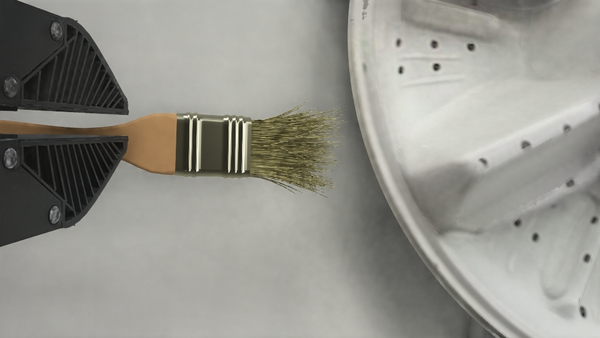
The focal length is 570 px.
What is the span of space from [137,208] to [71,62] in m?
0.097

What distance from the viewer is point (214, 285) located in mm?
253

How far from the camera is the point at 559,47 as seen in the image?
0.267 meters

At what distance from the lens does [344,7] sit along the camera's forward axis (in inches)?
10.95

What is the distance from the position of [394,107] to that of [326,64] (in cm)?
4.1

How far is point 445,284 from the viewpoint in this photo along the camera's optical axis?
0.808 feet

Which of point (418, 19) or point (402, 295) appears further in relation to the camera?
point (402, 295)

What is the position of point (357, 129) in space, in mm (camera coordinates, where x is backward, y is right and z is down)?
(-280, 28, -19)

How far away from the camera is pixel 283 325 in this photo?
264 millimetres

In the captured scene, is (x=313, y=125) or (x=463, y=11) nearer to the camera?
(x=313, y=125)

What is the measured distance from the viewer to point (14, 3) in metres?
0.129

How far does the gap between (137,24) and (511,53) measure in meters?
0.173

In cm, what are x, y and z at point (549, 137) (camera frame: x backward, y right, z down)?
(-23.3, 10.1, -1.3)

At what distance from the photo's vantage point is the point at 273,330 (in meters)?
0.262

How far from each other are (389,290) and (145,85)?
0.151 metres

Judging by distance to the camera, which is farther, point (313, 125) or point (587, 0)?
point (587, 0)

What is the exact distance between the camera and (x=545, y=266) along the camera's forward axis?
0.857 ft
